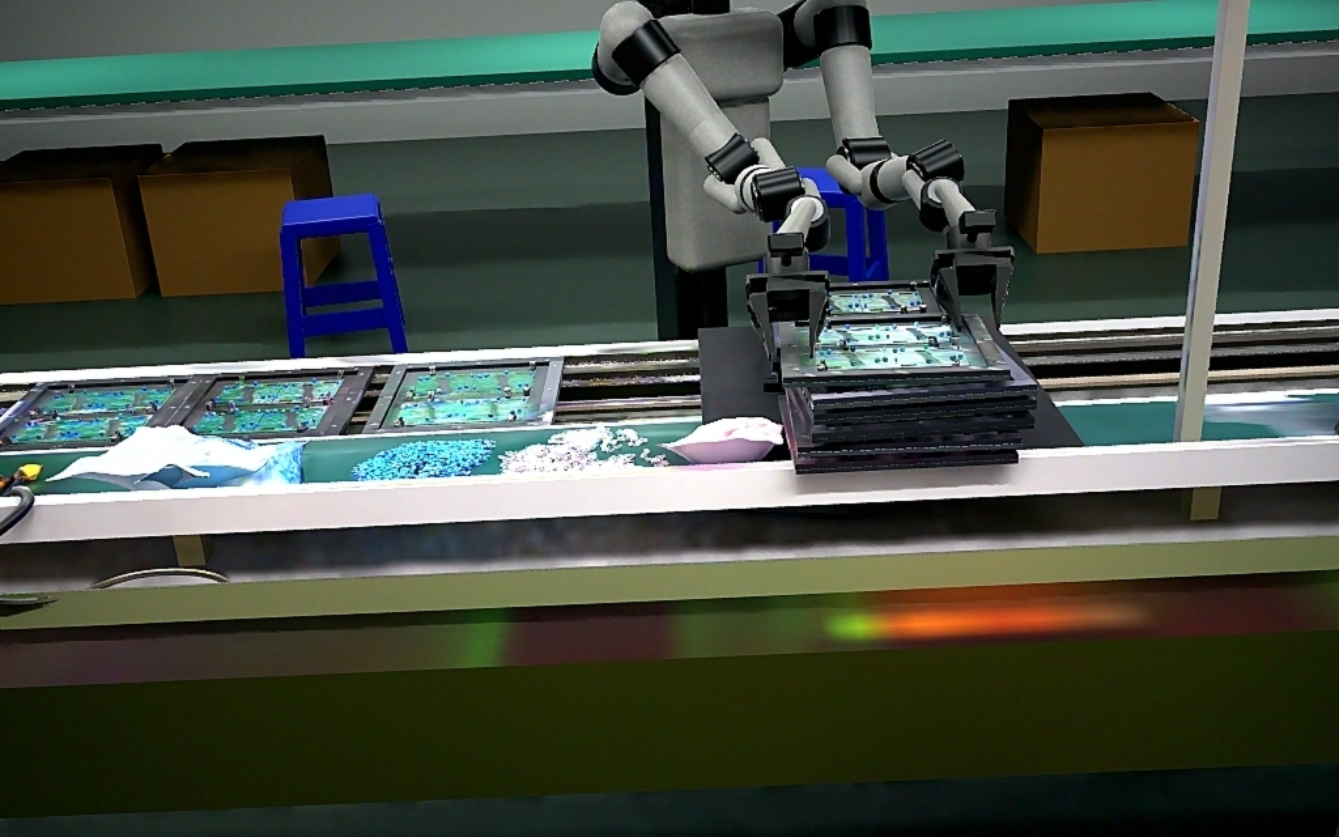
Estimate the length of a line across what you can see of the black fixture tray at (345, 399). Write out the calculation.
Actual size ≈ 26.6 cm
Opposite edges: (177, 409), (360, 400)
Size in pixels = √((360 - 177)² + (409 - 400)²) = 183 px
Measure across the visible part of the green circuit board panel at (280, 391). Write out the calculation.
Actual size ≈ 17.8 cm
Opposite edges: (219, 395), (338, 389)
Size in pixels = √((338 - 219)² + (395 - 389)²) = 119 px
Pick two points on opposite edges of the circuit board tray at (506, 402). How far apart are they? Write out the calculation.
Actual size ≈ 26.2 cm
Opposite edges: (377, 399), (559, 390)
Size in pixels = √((559 - 377)² + (399 - 390)²) = 182 px
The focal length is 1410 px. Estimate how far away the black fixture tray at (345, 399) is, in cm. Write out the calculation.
Distance from the camera = focal length × actual size / size in pixels = 1410 × 26.6 / 183 = 205.0 cm
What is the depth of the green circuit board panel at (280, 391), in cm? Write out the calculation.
Distance from the camera = focal length × actual size / size in pixels = 1410 × 17.8 / 119 = 210.9 cm
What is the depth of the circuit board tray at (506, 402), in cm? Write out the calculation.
Distance from the camera = focal length × actual size / size in pixels = 1410 × 26.2 / 182 = 203.0 cm
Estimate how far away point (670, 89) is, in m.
2.064
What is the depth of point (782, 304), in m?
1.757
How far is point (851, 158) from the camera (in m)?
2.133
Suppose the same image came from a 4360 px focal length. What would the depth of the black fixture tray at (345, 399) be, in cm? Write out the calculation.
Distance from the camera = focal length × actual size / size in pixels = 4360 × 26.6 / 183 = 633.7 cm
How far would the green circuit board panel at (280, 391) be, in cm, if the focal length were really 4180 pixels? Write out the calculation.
Distance from the camera = focal length × actual size / size in pixels = 4180 × 17.8 / 119 = 625.2 cm
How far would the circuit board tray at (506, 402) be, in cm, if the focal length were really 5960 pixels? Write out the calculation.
Distance from the camera = focal length × actual size / size in pixels = 5960 × 26.2 / 182 = 858.0 cm
